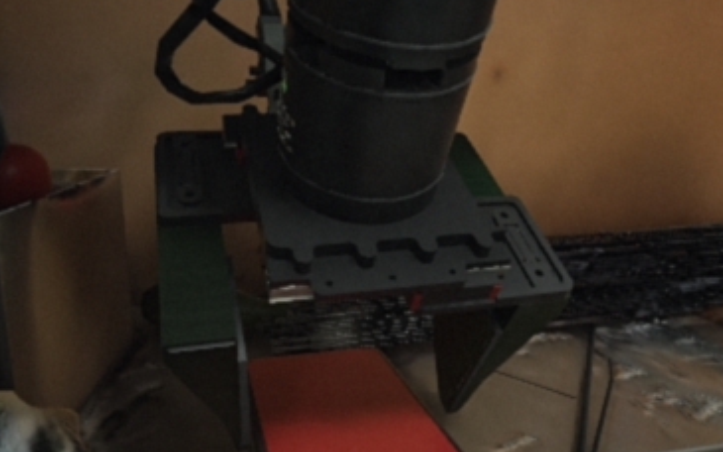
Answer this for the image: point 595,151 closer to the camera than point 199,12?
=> nope
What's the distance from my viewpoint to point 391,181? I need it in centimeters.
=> 17.5
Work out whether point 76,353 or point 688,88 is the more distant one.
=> point 688,88
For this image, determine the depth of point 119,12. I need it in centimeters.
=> 40.1
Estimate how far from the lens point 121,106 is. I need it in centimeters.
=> 41.2
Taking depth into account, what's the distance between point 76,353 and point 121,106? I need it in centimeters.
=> 20.5
